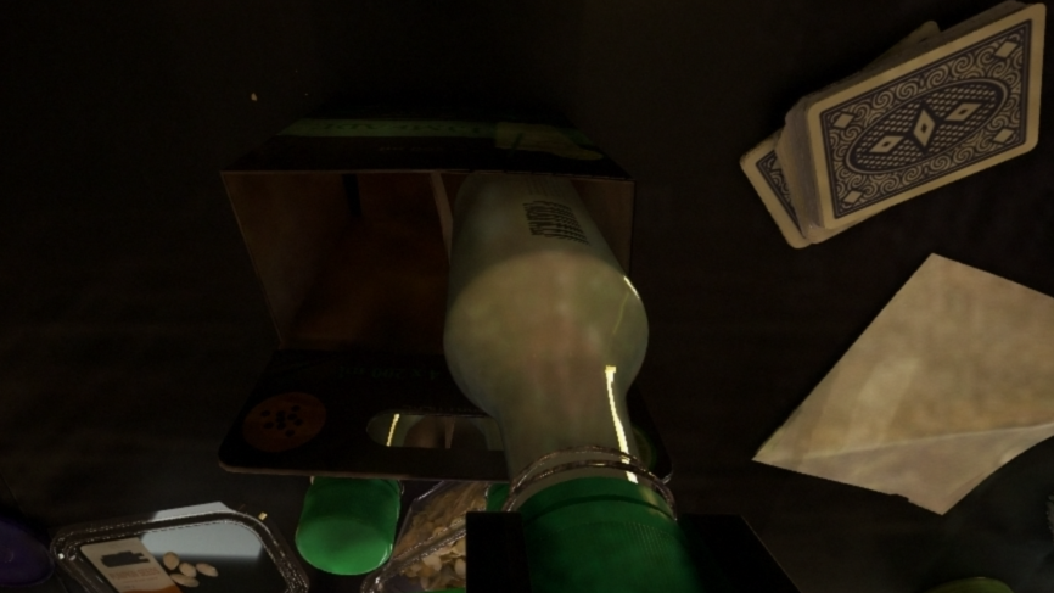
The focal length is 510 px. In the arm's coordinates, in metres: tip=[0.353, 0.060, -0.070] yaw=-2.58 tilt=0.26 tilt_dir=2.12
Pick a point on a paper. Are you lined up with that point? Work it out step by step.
Paper: at (924, 429)
Where the gripper would land: (579, 498)
Error right in the image ≈ 0.271 m
Error up in the image ≈ -0.165 m, ignoring height (the point only appears above the landing spot because of the viewpoint)
Image right, in the arm's axes = (cos(yaw), sin(yaw)) = (cos(-2.58), sin(-2.58)) = (-0.846, -0.533)
Image up, in the arm's axes = (-sin(yaw), cos(yaw)) = (0.533, -0.846)
Move = error right × image right + error up × image up = 0.271 × (-0.846, -0.533) + (-0.165) × (0.533, -0.846) = (-0.317, -0.005) m
Goal = tip + move = (0.353, 0.060) + (-0.317, -0.005) = (0.036, 0.055) m
Length of the move = √((-0.317)² + (-0.005)²) = 0.317 m
Lined up (within 0.02 m)? 0.317 ≥ 0.02, so no
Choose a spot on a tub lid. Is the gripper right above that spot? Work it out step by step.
Tub lid: at (254, 542)
Where the gripper would land: (579, 498)
Error right in the image ≈ -0.179 m
Error up in the image ≈ -0.284 m
Image right, in the arm's axes = (cos(yaw), sin(yaw)) = (cos(-2.58), sin(-2.58)) = (-0.846, -0.533)
Image up, in the arm's axes = (-sin(yaw), cos(yaw)) = (0.533, -0.846)
Move = error right × image right + error up × image up = -0.179 × (-0.846, -0.533) + (-0.284) × (0.533, -0.846) = (0.000, 0.336) m
Goal = tip + move = (0.353, 0.060) + (0.000, 0.336) = (0.353, 0.396) m
Length of the move = √(0.000² + 0.336²) = 0.336 m
Lined up (within 0.02 m)? 0.336 ≥ 0.02, so no
